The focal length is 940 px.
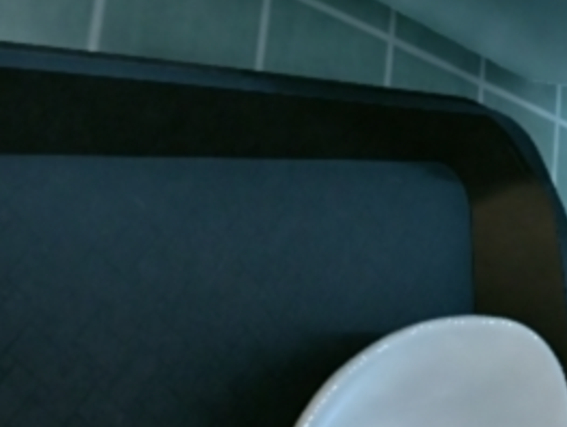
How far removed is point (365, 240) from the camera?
10.25 inches

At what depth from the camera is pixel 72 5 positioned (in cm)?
20.6

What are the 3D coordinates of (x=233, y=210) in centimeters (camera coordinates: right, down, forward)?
(-1.2, -0.1, 22.9)

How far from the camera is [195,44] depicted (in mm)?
228

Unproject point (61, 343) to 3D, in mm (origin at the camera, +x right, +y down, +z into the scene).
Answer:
(-45, 27, 197)

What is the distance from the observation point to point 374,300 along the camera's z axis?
262mm

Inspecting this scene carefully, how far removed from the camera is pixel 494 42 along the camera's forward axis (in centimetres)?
28.0

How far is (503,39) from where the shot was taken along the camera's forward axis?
0.899 ft

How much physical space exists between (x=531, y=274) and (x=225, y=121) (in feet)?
0.393

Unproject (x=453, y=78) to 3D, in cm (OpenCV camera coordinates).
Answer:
(5.5, -4.3, 29.8)

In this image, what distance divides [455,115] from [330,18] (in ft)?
0.152

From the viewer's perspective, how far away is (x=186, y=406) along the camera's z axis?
0.715ft

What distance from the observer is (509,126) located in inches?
11.08

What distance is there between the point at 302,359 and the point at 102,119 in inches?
3.30

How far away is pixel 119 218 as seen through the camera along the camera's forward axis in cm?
20.7
